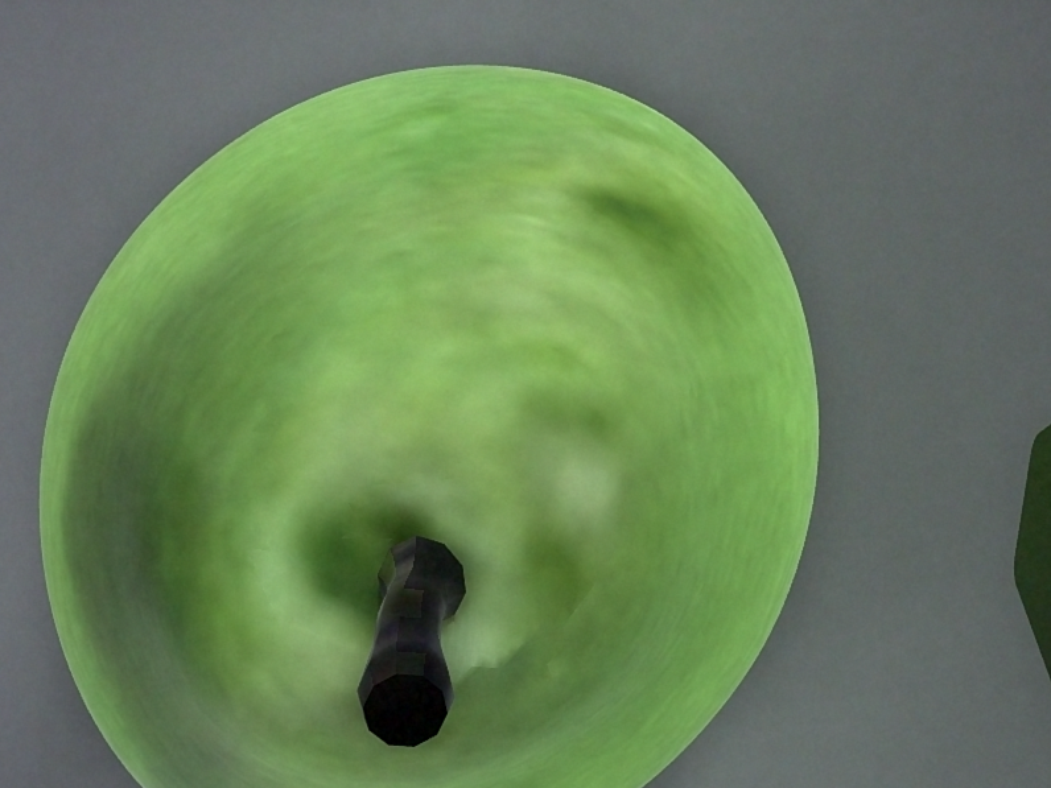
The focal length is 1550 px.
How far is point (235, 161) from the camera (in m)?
0.129
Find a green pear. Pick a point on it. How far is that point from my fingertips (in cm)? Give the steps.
Where the fingertips would meet: at (484, 499), depth ~ 10.6 cm
Green pear: at (446, 584), depth ~ 8.5 cm
Ahead = object depth - fingertip depth = 8.5 - 10.6 = -2.1 cm
Right of the fingertips ~ 0.0 cm
Down from the fingertips ~ 0.4 cm
Straight-line distance = sqrt(ahead**2 + right**2 + down**2) = sqrt((-2.1)**2 + 0.0**2 + 0.4**2) = 2.1 cm
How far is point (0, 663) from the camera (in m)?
0.171
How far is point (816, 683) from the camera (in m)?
0.171
